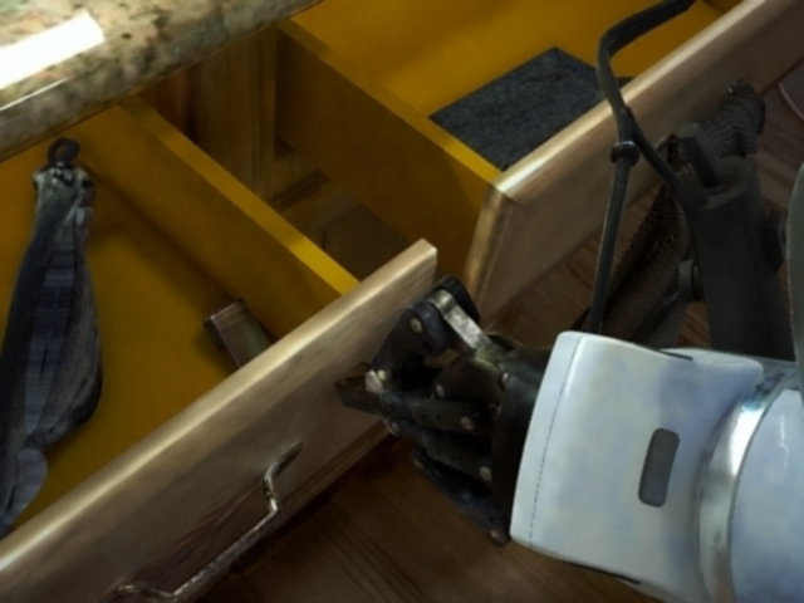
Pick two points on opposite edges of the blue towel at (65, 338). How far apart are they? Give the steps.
Physical size ≈ 5.1 cm
Edges: (4, 338), (100, 338)
Size in the image = 100 − 4 = 96 px
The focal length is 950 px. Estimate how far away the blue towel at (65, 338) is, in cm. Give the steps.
Distance = focal length × physical size ÷ size in the image = 950 × 5.1 ÷ 96 = 50.5 cm
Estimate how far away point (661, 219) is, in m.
0.685
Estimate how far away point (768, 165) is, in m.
1.862
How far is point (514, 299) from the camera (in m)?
0.621
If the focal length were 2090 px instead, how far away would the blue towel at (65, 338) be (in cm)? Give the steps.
Distance = focal length × physical size ÷ size in the image = 2090 × 5.1 ÷ 96 = 111.0 cm
